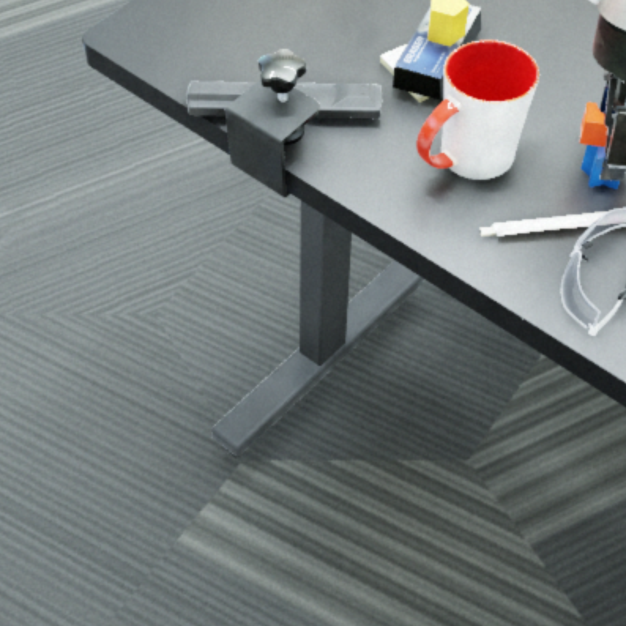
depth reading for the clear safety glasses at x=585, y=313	1.10 m.
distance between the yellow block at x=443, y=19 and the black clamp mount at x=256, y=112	0.22 m.
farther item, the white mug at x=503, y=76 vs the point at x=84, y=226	The point at x=84, y=226.
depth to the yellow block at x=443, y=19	1.28 m.
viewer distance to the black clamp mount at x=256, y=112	1.22 m.
